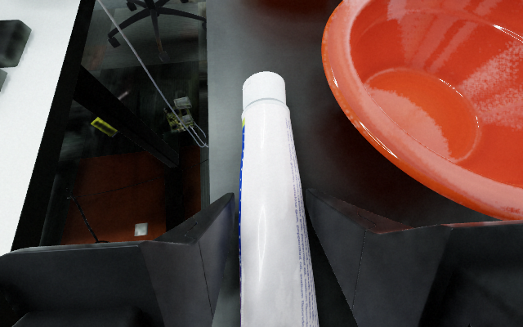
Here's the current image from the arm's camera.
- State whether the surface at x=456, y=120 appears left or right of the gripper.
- right
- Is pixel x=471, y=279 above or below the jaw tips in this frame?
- below
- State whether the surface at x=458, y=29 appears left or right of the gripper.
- right
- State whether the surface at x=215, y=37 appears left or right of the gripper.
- left
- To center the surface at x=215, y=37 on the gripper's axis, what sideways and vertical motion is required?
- 0.047 metres to the left, 0.119 metres up
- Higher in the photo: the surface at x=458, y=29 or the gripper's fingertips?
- the surface at x=458, y=29
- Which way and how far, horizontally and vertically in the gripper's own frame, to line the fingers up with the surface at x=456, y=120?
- 0.150 metres to the right, 0.043 metres up
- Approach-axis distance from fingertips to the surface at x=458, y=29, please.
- ~0.059 metres
